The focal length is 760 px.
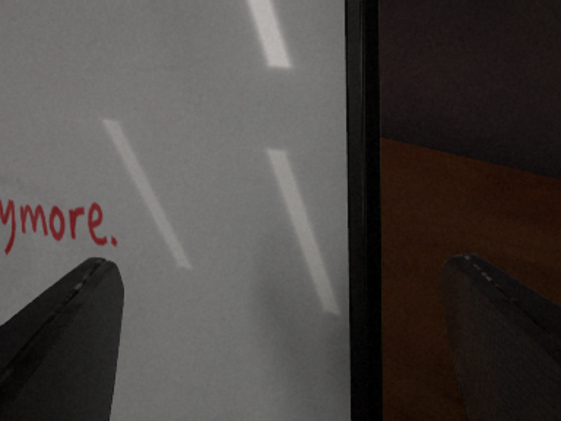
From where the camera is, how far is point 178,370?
207mm

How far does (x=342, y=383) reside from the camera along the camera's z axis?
0.549 feet

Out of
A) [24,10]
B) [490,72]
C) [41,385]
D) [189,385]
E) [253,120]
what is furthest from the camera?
[490,72]

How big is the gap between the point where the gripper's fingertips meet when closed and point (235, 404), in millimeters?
64

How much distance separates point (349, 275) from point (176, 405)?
7.6 cm

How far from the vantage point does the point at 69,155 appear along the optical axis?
23.2 centimetres

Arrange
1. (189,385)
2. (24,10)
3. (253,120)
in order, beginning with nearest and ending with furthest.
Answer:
1. (253,120)
2. (189,385)
3. (24,10)

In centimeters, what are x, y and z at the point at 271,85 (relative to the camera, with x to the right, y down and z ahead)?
(-0.2, -2.8, 17.2)

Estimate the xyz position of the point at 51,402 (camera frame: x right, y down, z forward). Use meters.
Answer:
(-0.031, 0.026, 0.104)

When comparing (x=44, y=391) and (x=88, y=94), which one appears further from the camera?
(x=88, y=94)

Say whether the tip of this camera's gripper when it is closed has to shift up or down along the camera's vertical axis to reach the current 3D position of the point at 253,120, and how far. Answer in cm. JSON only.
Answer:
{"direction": "up", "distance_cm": 2.8}

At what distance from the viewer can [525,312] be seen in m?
0.11

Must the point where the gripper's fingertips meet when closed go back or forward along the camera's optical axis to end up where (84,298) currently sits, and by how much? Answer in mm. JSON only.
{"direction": "back", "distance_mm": 22}

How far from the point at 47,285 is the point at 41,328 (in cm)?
14.8

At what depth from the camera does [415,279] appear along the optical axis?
301mm

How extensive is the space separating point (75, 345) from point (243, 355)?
0.08m

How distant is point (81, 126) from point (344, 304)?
0.10 meters

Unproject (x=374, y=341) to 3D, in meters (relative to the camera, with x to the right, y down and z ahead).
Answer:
(0.020, 0.027, 0.160)

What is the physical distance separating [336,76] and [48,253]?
0.426 feet

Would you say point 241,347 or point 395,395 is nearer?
point 241,347

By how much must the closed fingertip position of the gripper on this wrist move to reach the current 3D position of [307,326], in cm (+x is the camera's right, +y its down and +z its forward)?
(0.7, 1.9, 2.8)

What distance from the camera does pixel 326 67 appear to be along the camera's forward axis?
0.526 ft

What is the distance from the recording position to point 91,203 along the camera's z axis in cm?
22.6

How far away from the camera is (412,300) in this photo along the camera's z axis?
29.7 centimetres

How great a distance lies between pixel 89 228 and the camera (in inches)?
9.00
